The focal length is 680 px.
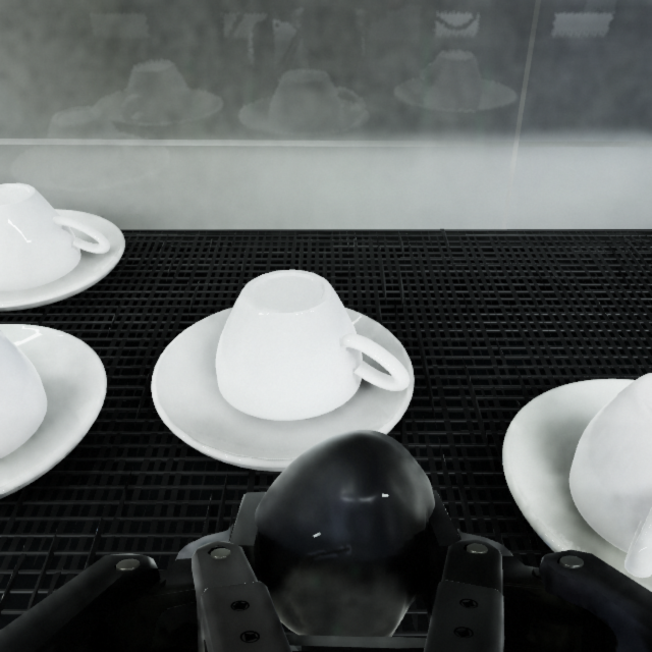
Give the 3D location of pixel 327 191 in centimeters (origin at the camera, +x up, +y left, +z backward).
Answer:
(9.2, -0.1, -46.3)

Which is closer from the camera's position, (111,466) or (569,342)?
(111,466)

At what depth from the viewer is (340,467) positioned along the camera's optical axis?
0.484ft

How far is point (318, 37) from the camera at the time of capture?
1.335 feet

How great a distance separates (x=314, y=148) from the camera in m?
0.446

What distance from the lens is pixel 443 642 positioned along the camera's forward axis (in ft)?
0.353

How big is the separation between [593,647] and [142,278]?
13.38 inches

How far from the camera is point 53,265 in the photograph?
39.2cm

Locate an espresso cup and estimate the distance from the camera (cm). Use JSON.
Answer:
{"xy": [285, 352], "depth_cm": 28.6}

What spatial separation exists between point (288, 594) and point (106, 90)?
0.361 metres

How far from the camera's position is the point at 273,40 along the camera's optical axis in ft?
1.338

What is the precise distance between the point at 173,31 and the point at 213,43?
0.024 m

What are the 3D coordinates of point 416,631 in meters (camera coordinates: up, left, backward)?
(-0.103, -0.030, -0.229)

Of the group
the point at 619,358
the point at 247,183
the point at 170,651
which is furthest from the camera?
the point at 247,183

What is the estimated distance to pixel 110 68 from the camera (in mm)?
417

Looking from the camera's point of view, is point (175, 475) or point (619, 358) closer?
point (175, 475)

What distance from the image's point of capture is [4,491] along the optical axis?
253 mm

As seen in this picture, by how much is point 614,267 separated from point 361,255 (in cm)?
16.3
